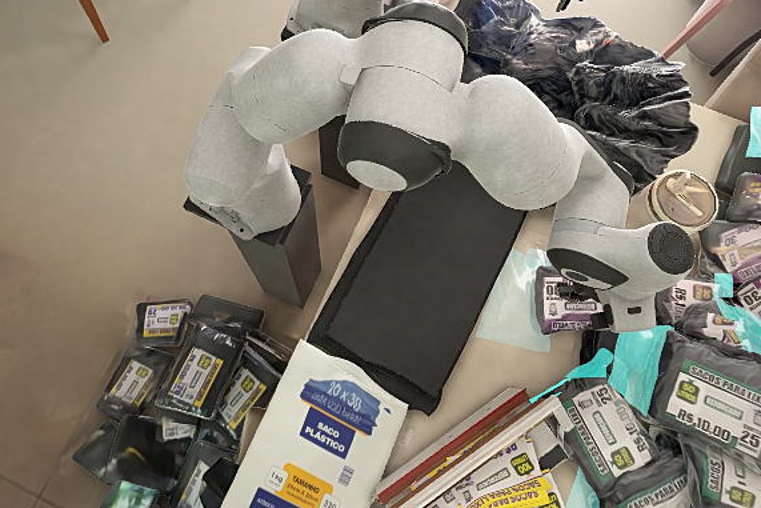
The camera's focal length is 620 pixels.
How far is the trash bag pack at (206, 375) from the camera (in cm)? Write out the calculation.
Actual size ≈ 15.6 cm
Opposite edges: (176, 362), (227, 384)
Apparent size = √((227 − 176)² + (384 − 362)²) = 56 px
Depth = focal length × actual size ÷ apparent size = 620 × 15.6 ÷ 56 = 172.7 cm
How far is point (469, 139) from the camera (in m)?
0.635
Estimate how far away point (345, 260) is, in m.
1.208
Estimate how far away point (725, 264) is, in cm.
113.4
